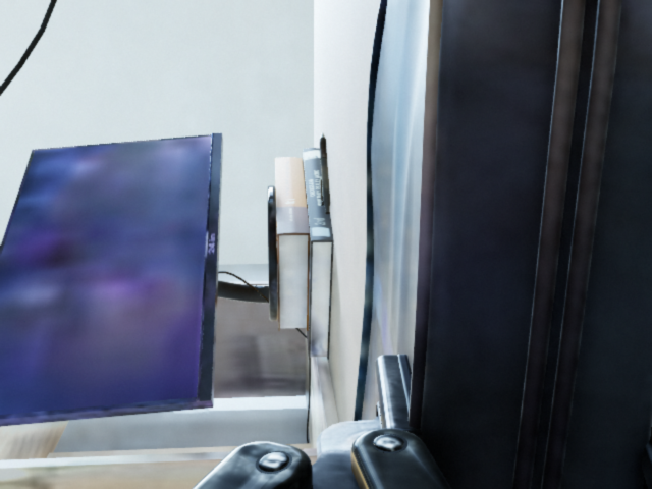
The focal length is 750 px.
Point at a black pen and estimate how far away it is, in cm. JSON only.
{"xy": [324, 163], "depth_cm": 105.0}
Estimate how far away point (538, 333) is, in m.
0.117
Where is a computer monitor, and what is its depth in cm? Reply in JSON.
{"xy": [146, 290], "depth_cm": 102.7}
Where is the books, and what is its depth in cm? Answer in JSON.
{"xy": [323, 293], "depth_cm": 102.0}
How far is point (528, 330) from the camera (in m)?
0.119
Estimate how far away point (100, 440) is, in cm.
138.7
